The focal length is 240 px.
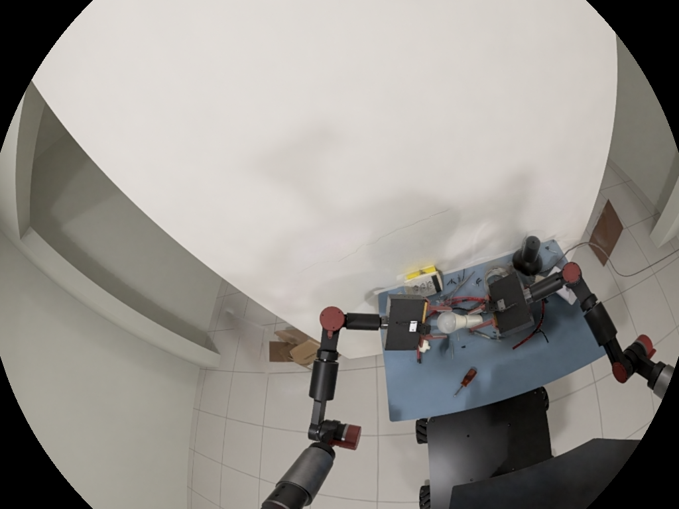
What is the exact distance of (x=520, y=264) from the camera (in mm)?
639

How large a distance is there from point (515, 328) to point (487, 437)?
0.681m

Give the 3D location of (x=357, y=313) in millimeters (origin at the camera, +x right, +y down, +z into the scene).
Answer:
(43, 146, 586)

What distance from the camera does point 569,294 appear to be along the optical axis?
49.0cm

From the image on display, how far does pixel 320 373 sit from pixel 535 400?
38.49 inches

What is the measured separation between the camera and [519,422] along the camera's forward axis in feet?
2.162

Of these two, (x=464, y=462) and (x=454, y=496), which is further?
(x=464, y=462)

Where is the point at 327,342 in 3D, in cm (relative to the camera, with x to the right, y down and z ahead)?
(-2.8, 20.4, 53.7)

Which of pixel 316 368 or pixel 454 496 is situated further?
pixel 316 368

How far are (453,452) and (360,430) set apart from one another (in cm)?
68.0

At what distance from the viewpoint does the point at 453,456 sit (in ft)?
2.327

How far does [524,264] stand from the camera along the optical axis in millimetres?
624

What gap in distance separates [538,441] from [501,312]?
775mm

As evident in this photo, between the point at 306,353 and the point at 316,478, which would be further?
the point at 306,353

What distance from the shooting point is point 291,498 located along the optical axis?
224 mm

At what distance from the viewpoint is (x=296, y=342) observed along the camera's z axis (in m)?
1.701

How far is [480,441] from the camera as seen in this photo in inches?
27.51
